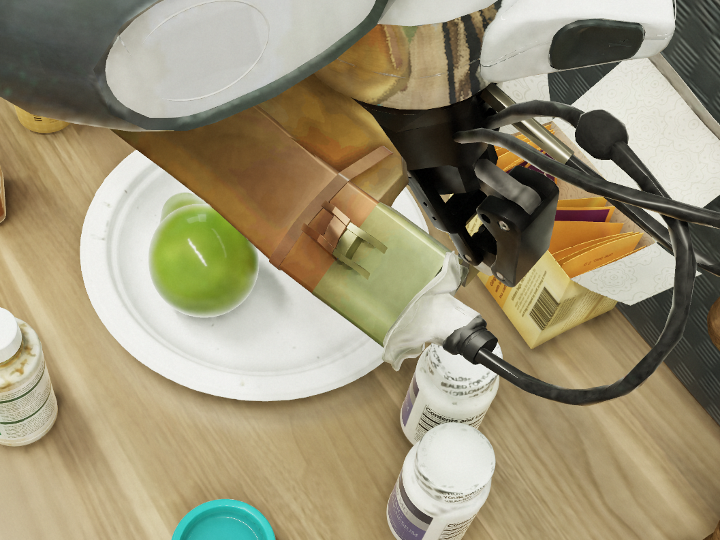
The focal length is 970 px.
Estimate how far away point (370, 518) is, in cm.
54.2
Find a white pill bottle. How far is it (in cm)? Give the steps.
Pixel: (418, 518)
Endpoints: (395, 485), (469, 524)
Apparent span = √((469 - 395)² + (524 - 485)²) = 84 px
True span ≈ 4.4 cm
Distance = focal length · true span / apparent span = 970 · 4.4 / 84 = 50.8 cm
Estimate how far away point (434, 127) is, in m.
0.35
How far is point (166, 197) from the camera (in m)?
0.64
